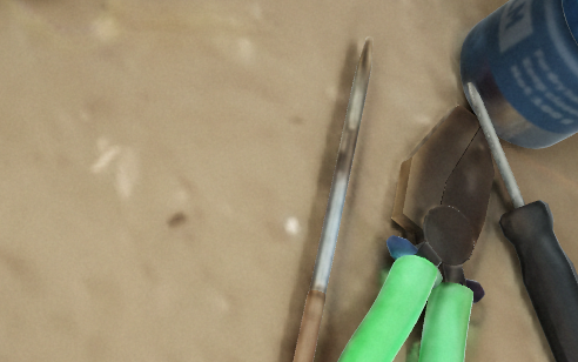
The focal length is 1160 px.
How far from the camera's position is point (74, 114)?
1.416ft

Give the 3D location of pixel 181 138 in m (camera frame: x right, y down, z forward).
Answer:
(-0.042, -0.017, 0.450)

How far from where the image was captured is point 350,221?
0.476 m

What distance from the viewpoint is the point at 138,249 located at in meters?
0.426

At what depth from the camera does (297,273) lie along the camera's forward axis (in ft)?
1.495

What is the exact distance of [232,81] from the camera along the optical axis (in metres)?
0.470

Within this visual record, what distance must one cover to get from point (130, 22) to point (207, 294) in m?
0.112

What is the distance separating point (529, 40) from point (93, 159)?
0.188 meters

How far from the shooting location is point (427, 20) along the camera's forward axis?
1.745 ft

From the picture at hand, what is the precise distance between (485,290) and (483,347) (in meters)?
0.025

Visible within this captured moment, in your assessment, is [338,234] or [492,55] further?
[492,55]

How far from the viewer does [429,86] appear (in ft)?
1.705

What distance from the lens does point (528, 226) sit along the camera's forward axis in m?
0.496

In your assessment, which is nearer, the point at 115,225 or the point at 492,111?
the point at 115,225

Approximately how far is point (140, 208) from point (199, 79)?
63 millimetres

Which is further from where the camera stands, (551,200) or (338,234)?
(551,200)

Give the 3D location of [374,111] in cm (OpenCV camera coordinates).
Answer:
(3.7, -3.0, 50.0)
